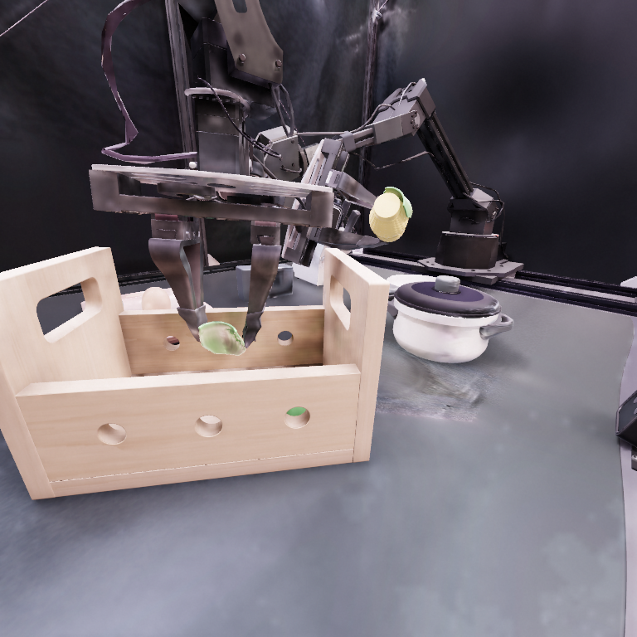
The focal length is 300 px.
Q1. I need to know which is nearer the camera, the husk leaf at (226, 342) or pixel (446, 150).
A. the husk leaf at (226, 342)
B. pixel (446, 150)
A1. A

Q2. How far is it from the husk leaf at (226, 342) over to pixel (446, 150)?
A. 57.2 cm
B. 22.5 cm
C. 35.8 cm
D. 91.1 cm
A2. A

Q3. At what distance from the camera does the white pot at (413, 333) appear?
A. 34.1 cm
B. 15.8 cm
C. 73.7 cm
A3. A

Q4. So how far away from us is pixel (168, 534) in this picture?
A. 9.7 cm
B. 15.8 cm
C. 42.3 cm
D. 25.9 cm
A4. B

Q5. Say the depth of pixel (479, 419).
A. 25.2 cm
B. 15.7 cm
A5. A

